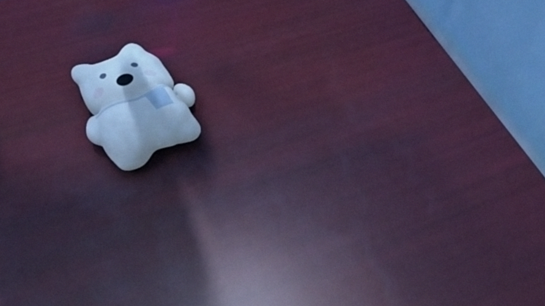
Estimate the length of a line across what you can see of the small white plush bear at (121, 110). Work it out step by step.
Real size ≈ 5.8 cm
Opposite edges: (86, 125), (185, 84)
Size in the image = √((185 − 86)² + (125 − 84)²) = 107 px
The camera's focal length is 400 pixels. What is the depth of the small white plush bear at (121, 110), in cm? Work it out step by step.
Distance = focal length × real size ÷ size in the image = 400 × 5.8 ÷ 107 = 21.7 cm
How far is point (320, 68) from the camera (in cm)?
26.1
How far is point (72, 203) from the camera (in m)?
0.214
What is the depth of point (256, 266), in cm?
20.3
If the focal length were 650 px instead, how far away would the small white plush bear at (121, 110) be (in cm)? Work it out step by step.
Distance = focal length × real size ÷ size in the image = 650 × 5.8 ÷ 107 = 35.2 cm
